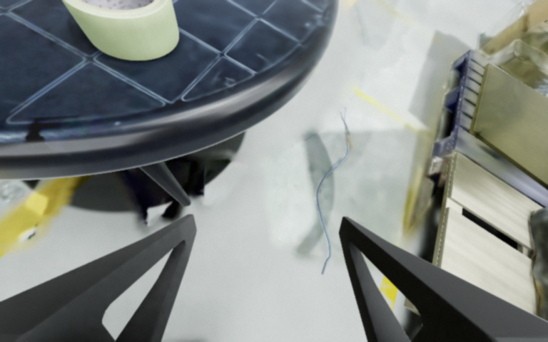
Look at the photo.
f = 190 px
Question: Work out how far the spot at [130, 334] is from the camera's viewpoint.
Answer: About 7.8 cm

Question: If you stretched a string from the spot at [27, 313] straight to the spot at [175, 267], how long would it be?
Answer: About 5.5 cm

Question: i need the depth for the spot at [175, 267]
Answer: About 9.5 cm

